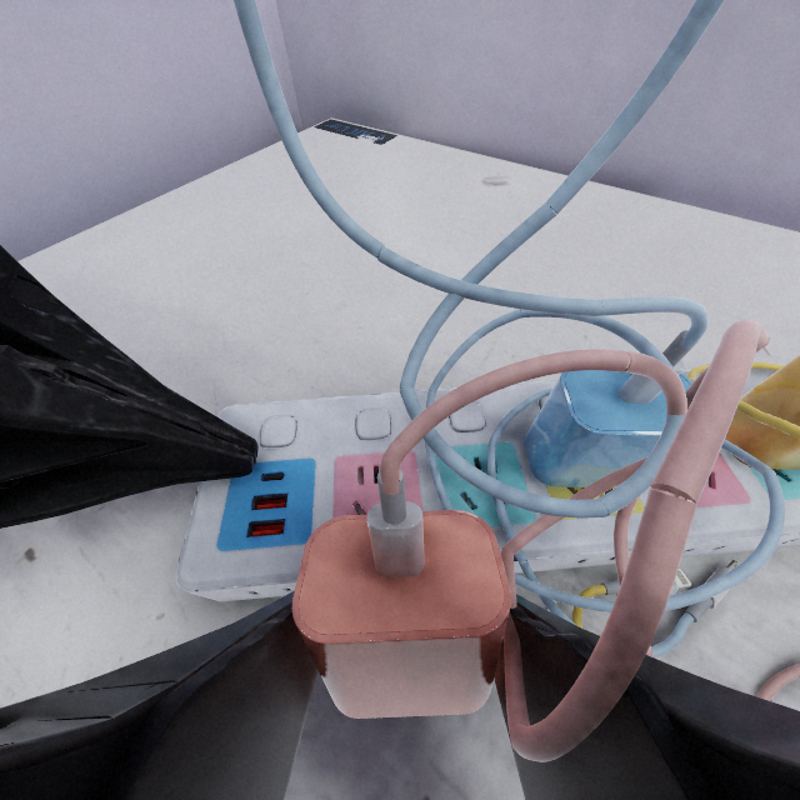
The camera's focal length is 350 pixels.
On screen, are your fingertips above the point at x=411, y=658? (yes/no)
yes
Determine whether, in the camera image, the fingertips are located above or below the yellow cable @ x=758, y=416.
below
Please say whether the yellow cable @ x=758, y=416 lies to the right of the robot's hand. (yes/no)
yes
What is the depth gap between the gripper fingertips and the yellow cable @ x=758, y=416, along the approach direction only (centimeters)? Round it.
3
